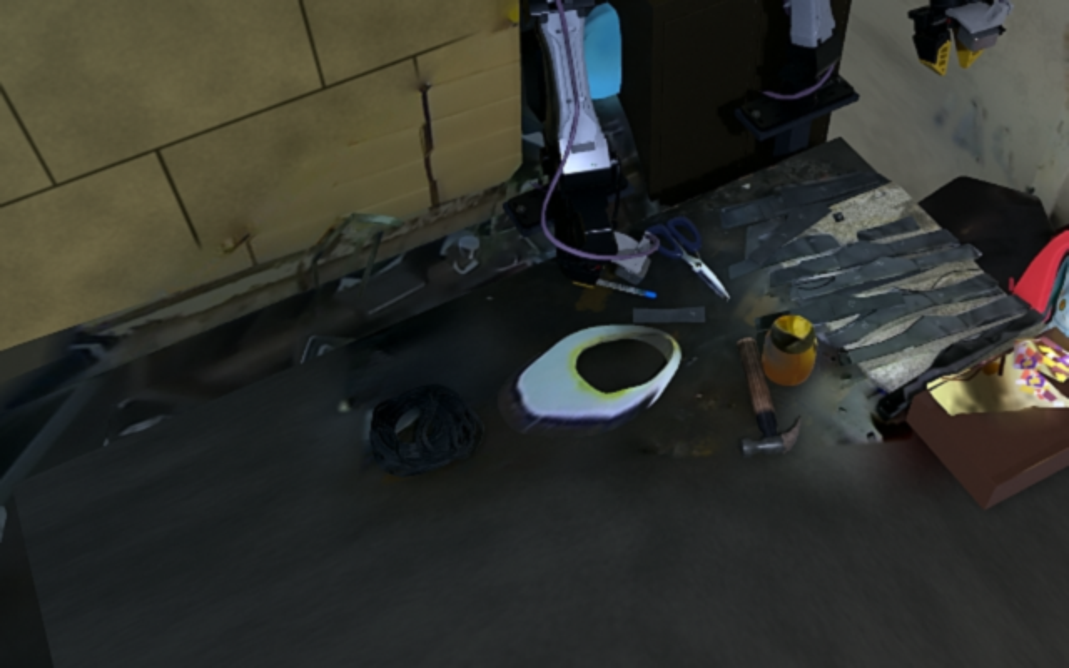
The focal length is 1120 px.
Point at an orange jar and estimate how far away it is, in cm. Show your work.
Position in the image: (790, 371)
Edges: (761, 355), (813, 364)
Apparent size = √((813 − 761)² + (364 − 355)²) = 53 px
True size ≈ 7.4 cm
Depth = focal length × true size ÷ apparent size = 1120 × 7.4 ÷ 53 = 156.4 cm
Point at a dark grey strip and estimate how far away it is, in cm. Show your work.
Position in the image: (685, 313)
Edges: (633, 313), (704, 313)
Apparent size = 704 − 633 = 71 px
True size ≈ 11.0 cm
Depth = focal length × true size ÷ apparent size = 1120 × 11.0 ÷ 71 = 173.5 cm
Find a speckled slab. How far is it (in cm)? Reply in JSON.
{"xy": [882, 209], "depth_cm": 184.5}
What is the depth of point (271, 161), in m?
2.002
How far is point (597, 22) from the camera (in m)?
2.159
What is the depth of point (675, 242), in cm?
182.7
